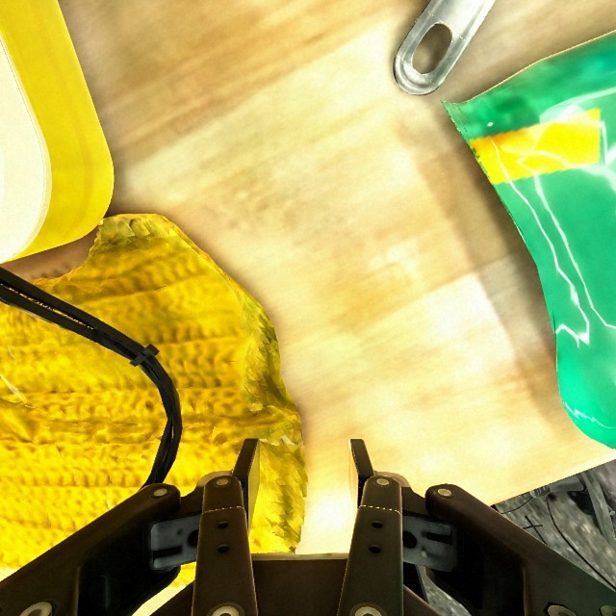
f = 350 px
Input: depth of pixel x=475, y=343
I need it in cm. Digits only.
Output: 17
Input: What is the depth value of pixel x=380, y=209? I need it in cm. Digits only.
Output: 15
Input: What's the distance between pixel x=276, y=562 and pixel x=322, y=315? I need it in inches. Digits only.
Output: 4
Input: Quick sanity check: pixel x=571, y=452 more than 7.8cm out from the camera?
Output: yes
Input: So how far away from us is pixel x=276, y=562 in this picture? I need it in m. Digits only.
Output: 0.09
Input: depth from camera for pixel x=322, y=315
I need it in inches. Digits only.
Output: 6
